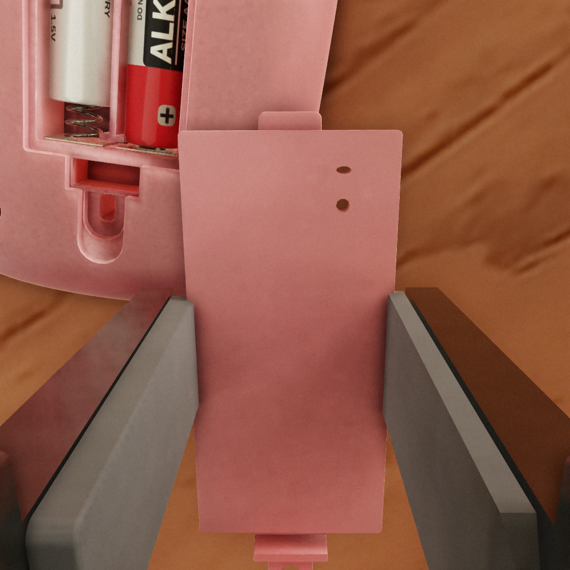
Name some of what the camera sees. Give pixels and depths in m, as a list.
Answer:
- pink battery cover (245, 264): 0.068 m

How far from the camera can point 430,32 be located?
0.352 ft

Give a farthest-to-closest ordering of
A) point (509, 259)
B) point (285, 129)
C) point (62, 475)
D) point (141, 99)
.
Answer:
point (509, 259)
point (141, 99)
point (285, 129)
point (62, 475)

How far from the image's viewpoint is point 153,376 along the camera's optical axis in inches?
1.98

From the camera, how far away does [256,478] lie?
0.076m

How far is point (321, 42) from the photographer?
89mm

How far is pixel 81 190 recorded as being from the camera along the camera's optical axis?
0.094m

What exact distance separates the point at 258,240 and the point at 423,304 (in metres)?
0.021

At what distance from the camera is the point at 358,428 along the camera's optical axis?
7.4 cm

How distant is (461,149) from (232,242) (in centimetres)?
6.6

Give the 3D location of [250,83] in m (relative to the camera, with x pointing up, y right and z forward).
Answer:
(0.031, -0.005, 0.088)

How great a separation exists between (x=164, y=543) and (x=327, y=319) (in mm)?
103

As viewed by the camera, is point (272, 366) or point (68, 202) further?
point (68, 202)

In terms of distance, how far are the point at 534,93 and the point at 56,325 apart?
110mm

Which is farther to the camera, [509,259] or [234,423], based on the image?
[509,259]

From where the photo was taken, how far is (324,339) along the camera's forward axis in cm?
7.1

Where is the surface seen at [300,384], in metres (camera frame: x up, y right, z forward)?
(-0.013, 0.002, 0.072)

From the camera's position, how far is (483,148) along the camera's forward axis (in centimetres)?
11.4
